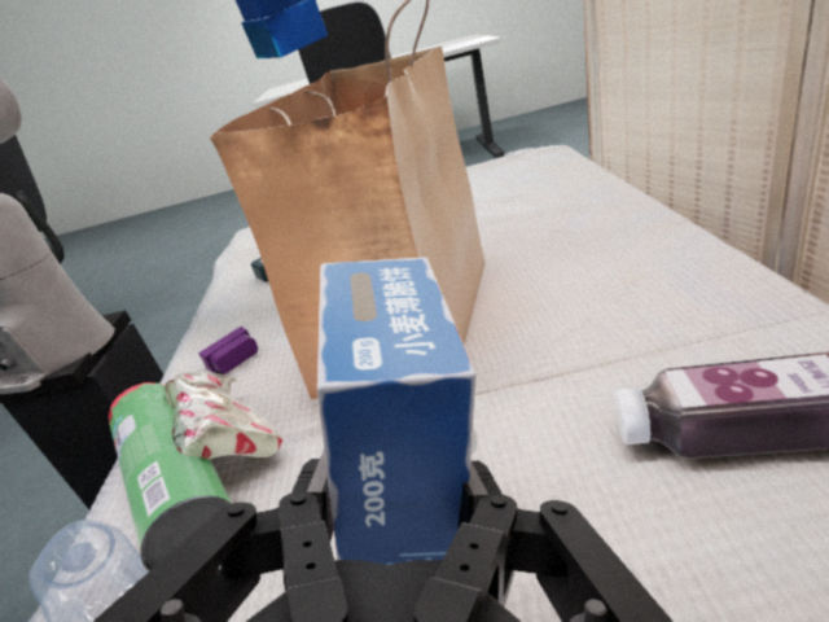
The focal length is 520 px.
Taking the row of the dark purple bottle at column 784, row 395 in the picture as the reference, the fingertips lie below it.
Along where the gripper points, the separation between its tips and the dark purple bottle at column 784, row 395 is 14.8 cm.
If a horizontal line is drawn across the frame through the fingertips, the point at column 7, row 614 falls below it.
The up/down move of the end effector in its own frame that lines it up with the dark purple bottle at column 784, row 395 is 2.3 cm down.
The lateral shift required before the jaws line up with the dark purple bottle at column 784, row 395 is 26.1 cm right.
